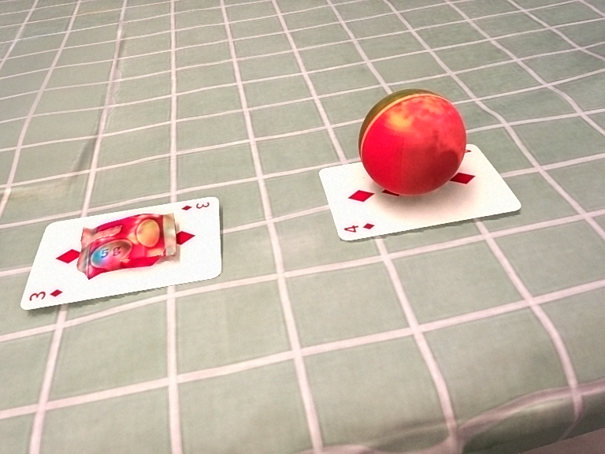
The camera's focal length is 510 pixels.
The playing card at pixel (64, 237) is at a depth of 25 centimetres.
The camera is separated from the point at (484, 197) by 24 centimetres.
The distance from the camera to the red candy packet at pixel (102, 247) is 23 centimetres.
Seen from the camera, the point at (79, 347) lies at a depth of 20 centimetres.
